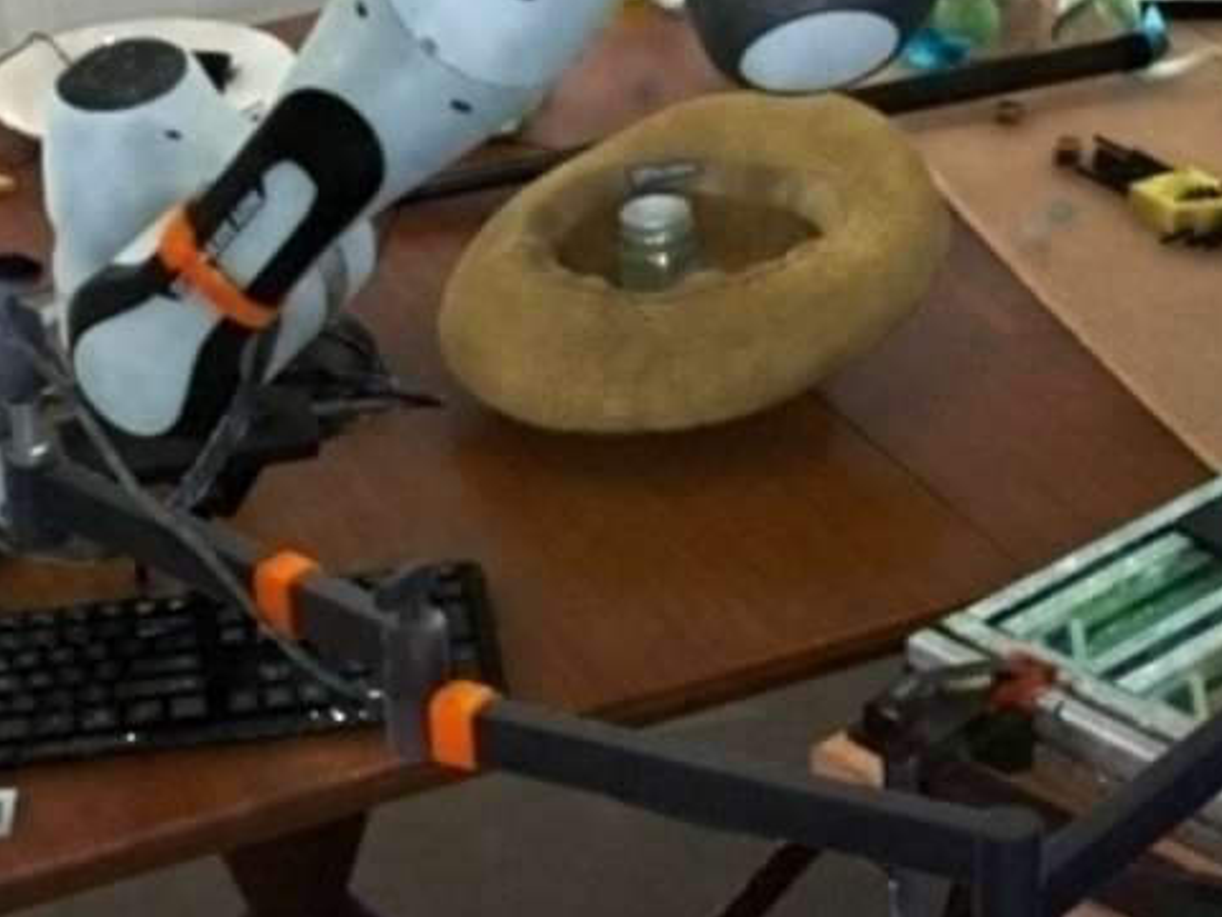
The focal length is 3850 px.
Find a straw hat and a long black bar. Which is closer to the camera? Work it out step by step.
Straw hat: at (772, 187), depth ≈ 239.4 cm
Long black bar: at (1017, 67), depth ≈ 266.0 cm
Compare the depths: 239.4 < 266.0
Answer: straw hat
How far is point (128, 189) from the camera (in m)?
1.94
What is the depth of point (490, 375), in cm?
229.4
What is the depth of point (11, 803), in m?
2.00
